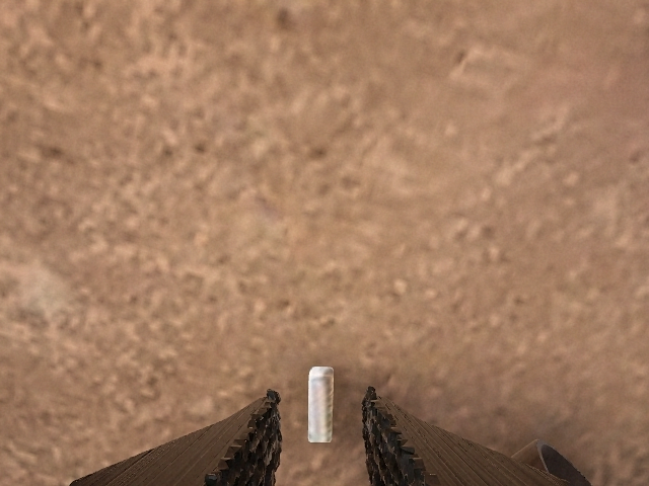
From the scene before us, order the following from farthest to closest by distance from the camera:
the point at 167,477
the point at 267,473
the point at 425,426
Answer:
the point at 267,473
the point at 425,426
the point at 167,477

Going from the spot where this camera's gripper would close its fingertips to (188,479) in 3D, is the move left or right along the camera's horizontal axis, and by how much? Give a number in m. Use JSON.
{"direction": "left", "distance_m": 0.019}

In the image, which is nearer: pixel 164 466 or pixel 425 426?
pixel 164 466

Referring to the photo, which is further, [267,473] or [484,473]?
[267,473]

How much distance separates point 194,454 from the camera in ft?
0.27

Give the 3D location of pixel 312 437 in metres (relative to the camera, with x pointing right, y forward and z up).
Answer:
(-0.003, 0.149, -0.058)

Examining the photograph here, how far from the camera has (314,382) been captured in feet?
0.47

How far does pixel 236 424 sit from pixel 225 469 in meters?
0.03

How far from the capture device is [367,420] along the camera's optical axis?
13.3cm

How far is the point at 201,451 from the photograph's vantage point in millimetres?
83

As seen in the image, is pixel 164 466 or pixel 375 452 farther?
pixel 375 452

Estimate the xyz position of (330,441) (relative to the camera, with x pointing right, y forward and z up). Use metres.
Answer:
(0.002, 0.150, -0.060)

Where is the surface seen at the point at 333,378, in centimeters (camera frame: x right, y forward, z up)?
(0.3, 14.5, -3.9)

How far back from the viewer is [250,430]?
95mm

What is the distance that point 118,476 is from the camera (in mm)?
71

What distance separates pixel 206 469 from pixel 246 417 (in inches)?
1.37

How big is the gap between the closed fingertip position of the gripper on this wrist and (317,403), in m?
0.005

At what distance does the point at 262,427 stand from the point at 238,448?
0.02m

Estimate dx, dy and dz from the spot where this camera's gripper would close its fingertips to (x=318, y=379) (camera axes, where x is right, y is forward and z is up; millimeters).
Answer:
(-1, 3, 9)

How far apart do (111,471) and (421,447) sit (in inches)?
1.95

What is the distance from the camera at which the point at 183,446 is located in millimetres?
86

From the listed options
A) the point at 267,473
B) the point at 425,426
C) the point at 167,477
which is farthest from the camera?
the point at 267,473

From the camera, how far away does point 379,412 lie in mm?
111

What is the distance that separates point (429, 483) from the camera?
6.7cm

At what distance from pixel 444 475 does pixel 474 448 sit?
16mm
